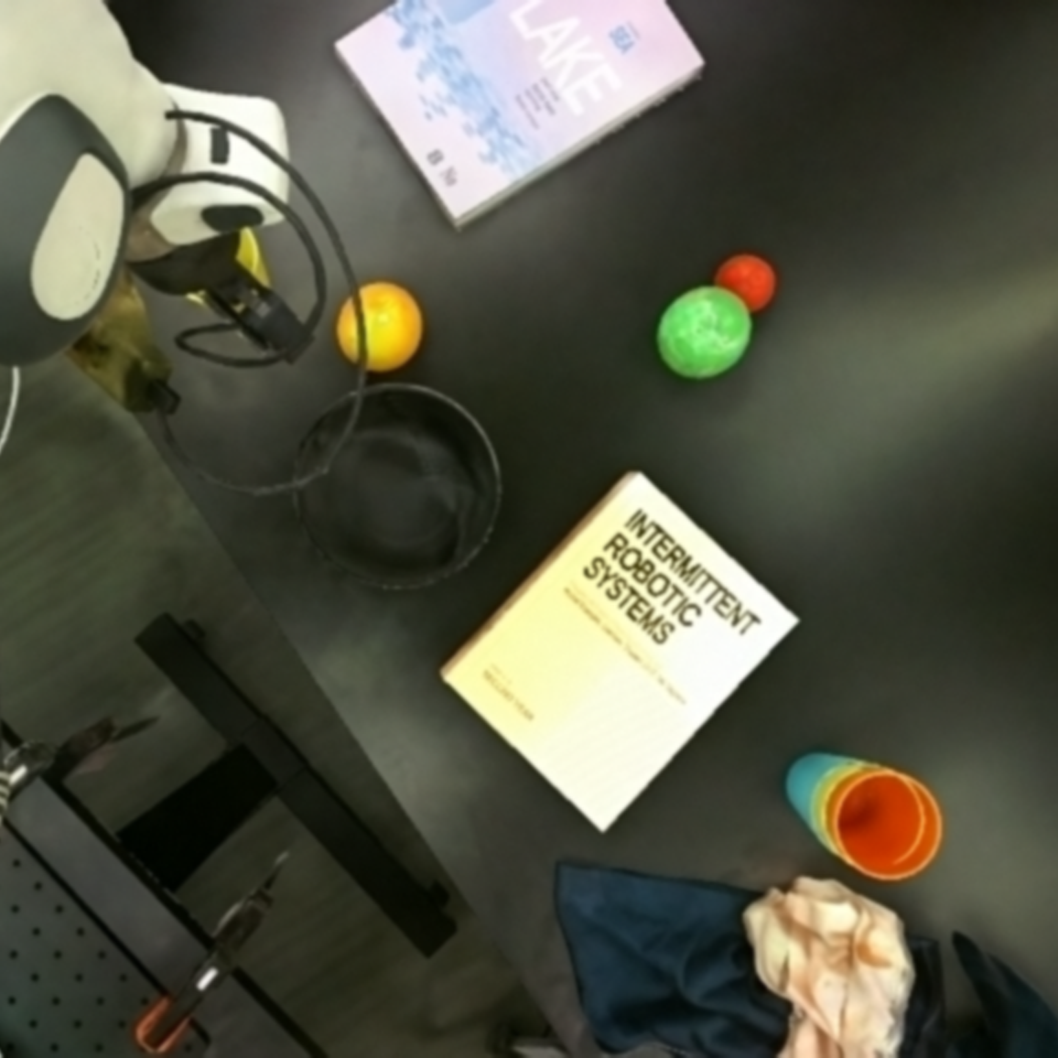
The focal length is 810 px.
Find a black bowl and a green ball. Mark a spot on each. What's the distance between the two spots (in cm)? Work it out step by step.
Black bowl: pixel (391, 481), depth ≈ 70.4 cm
Green ball: pixel (688, 325), depth ≈ 67.8 cm
Difference across the image ≈ 28.4 cm
Depth difference = 70.4 - 67.8 = 2.6 cm
Total distance = √(difference across the image² + depth difference²) = √(28.4² + 2.6²) = 28.5 cm
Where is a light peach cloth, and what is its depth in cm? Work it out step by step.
Pixel: (847, 933)
Edge pixels: (767, 987), (909, 952)
Apparent size = √((909 - 767)² + (987 - 952)²) = 146 px
Physical size ≈ 11.4 cm
Distance from the camera = focal length · physical size / apparent size = 810 · 11.4 / 146 = 63.2 cm
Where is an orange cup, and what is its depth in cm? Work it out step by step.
Pixel: (873, 827)
Edge pixels: (846, 859), (921, 784)
Apparent size = √((921 - 846)² + (859 - 784)²) = 106 px
Physical size ≈ 8.0 cm
Distance from the camera = focal length · physical size / apparent size = 810 · 8.0 / 106 = 61.1 cm
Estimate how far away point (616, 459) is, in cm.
74.0
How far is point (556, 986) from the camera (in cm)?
71.1
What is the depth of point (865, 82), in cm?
75.9
